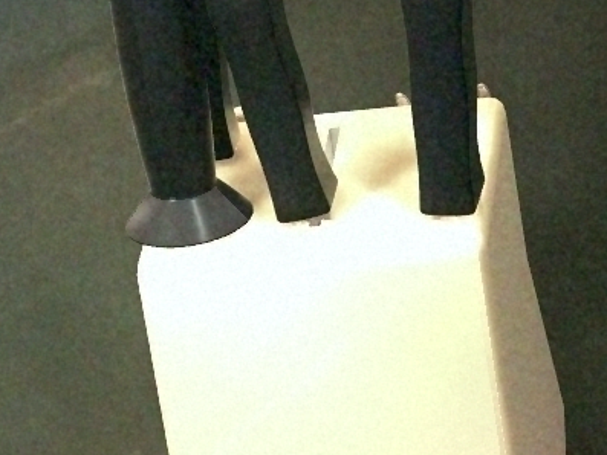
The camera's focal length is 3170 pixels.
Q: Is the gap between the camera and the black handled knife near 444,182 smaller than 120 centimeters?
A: yep
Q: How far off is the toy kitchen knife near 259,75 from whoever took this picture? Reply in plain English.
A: The depth of the toy kitchen knife near 259,75 is 59.5 centimeters.
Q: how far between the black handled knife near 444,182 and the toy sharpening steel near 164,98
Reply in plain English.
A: The Euclidean distance from the black handled knife near 444,182 to the toy sharpening steel near 164,98 measures 5.5 centimeters.
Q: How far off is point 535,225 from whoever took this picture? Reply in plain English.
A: The z-distance from the camera to point 535,225 is 75.4 centimeters.
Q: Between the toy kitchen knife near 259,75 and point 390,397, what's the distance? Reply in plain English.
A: The distance separating the toy kitchen knife near 259,75 and point 390,397 is roughly 6.8 centimeters.
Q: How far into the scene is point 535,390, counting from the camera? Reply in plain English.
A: In this image, the depth of point 535,390 is roughly 65.9 centimeters.
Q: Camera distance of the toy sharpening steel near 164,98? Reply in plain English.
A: The camera depth at the toy sharpening steel near 164,98 is 59.8 centimeters.
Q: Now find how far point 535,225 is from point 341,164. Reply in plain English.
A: A straight line from point 341,164 to point 535,225 would be 13.2 centimeters long.
